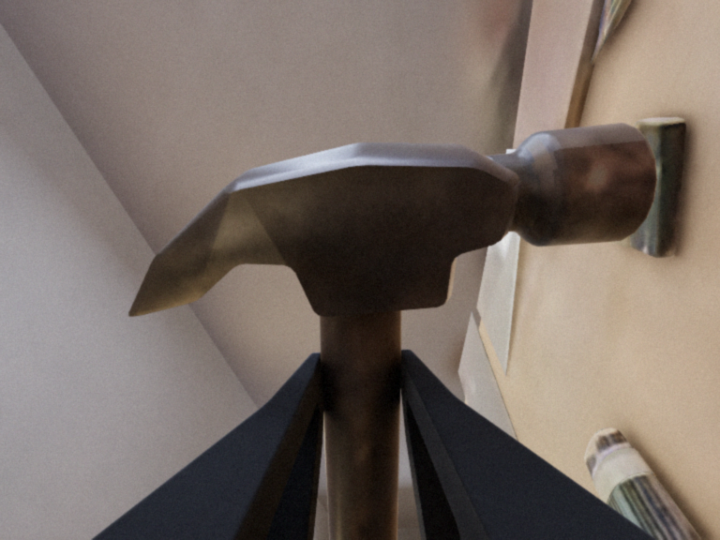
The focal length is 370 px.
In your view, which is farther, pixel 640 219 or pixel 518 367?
pixel 518 367

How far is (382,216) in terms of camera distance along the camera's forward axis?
7.7 cm

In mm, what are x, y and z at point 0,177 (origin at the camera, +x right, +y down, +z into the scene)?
(-1391, -357, 1426)

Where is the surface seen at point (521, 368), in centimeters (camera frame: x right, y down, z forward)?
(32.4, 19.8, 74.0)

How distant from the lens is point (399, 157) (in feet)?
0.240

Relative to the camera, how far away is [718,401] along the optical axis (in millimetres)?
306

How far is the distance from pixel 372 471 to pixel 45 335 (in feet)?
6.381

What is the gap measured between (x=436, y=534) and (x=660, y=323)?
0.390 m

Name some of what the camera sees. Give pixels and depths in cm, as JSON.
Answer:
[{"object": "hammer", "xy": [336, 223], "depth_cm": 7.8}, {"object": "pale grey strip", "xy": [491, 299], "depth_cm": 85.9}]

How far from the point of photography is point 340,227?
0.078m

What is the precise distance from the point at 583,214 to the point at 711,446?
0.391 metres

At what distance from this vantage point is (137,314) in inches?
3.70

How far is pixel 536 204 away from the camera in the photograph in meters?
0.078

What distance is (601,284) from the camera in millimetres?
446

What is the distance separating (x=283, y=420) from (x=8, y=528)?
195.1 cm

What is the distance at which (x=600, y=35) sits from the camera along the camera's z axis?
0.376 m

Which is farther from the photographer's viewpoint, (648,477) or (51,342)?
(51,342)
